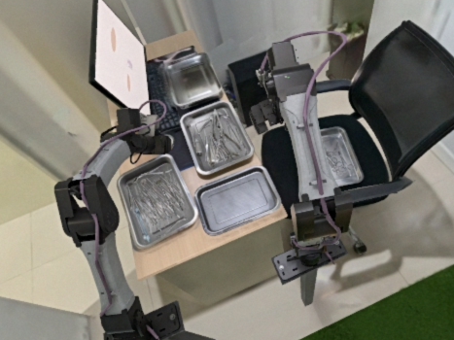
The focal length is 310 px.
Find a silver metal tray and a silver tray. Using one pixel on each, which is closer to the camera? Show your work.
Silver metal tray: pixel (257, 188), depth ≈ 103.9 cm
Silver tray: pixel (182, 76), depth ≈ 139.8 cm
Comparison: 103.9 < 139.8
Answer: silver metal tray
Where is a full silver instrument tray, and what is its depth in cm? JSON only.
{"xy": [121, 180], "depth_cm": 109.4}
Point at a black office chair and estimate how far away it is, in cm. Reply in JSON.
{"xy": [406, 106], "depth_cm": 110.1}
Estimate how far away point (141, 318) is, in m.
0.750
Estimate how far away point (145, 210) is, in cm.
103.2
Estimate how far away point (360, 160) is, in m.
1.338
